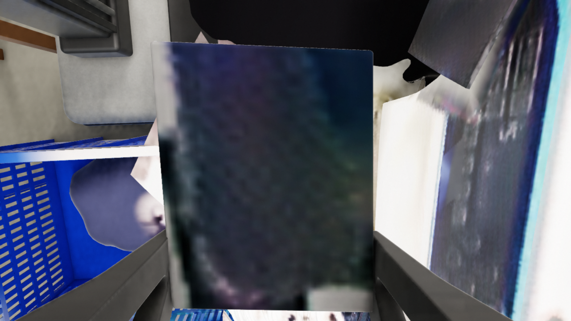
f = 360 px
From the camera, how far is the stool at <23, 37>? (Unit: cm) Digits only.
78.1
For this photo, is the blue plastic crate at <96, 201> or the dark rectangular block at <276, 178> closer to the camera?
dark rectangular block
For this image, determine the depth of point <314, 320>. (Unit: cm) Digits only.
34.7
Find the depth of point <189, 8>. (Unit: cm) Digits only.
84.3
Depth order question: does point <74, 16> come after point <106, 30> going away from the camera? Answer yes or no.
no
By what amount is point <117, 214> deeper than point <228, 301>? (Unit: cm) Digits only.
80.8
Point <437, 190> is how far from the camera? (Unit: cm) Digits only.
21.7
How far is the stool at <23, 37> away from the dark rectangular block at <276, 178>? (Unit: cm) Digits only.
93.2
